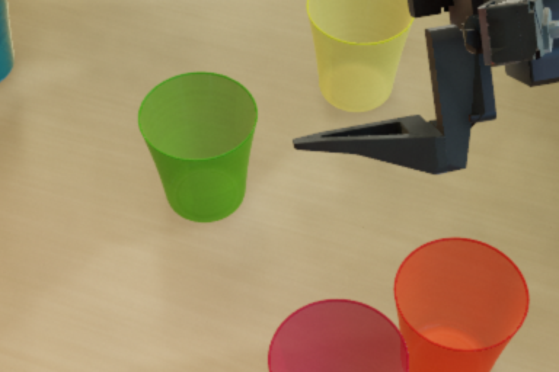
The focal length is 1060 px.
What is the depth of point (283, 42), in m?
0.839
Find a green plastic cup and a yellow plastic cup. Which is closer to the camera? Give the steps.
Green plastic cup: at (205, 164), depth ≈ 66.5 cm
Yellow plastic cup: at (342, 15), depth ≈ 79.2 cm
Depths: 66.5 < 79.2
Closer to the camera: green plastic cup
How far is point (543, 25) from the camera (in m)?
0.455
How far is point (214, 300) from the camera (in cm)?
69.6
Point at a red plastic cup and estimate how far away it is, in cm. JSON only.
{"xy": [485, 304], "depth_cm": 65.3}
